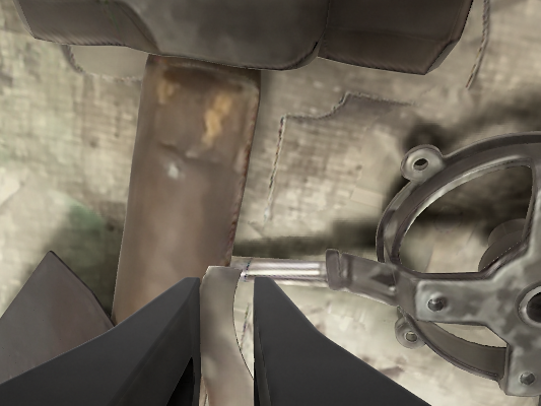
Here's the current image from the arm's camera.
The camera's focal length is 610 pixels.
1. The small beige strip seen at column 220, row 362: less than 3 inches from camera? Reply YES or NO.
NO
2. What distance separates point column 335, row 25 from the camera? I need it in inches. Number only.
5.7
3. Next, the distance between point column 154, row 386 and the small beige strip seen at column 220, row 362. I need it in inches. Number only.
1.6
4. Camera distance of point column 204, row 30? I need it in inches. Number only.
5.6
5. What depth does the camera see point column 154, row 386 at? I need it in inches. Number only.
2.7
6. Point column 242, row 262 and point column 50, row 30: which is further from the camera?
point column 242, row 262
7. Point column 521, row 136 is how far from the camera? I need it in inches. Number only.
7.1
